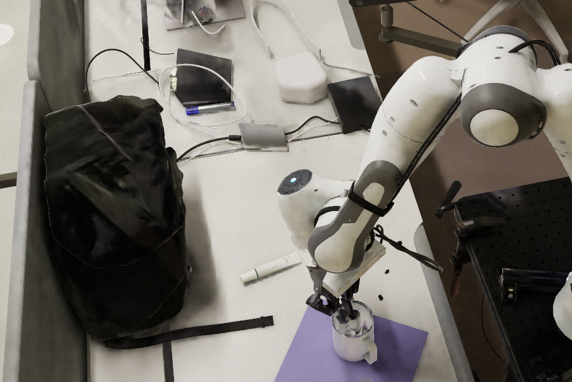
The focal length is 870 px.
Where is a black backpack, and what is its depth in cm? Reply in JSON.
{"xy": [127, 257], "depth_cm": 162.7}
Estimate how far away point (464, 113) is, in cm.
123.8
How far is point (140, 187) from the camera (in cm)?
165.6
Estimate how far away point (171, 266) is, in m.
1.764
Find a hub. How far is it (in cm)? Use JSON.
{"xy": [254, 140], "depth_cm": 215.9}
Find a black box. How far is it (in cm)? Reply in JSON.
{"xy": [350, 107], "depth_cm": 219.9}
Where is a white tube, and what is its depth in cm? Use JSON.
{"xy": [292, 259], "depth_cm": 193.6}
